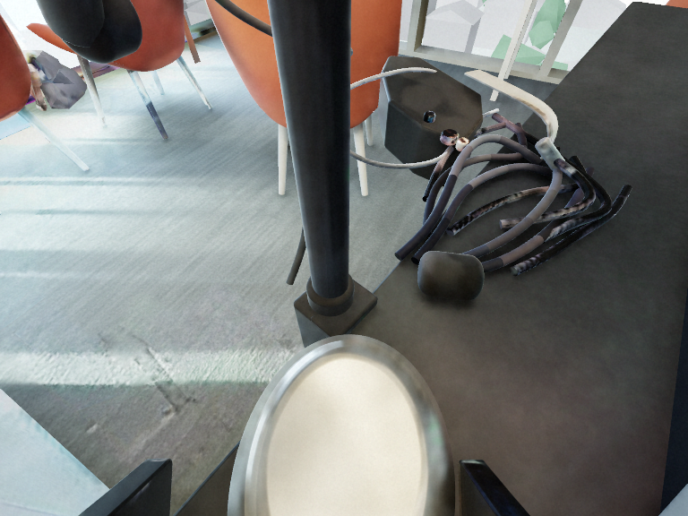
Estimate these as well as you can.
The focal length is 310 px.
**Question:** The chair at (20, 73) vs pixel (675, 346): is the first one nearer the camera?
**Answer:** no

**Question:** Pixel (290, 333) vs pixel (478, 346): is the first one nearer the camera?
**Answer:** no

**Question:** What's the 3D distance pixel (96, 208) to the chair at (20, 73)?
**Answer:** 55.0 centimeters

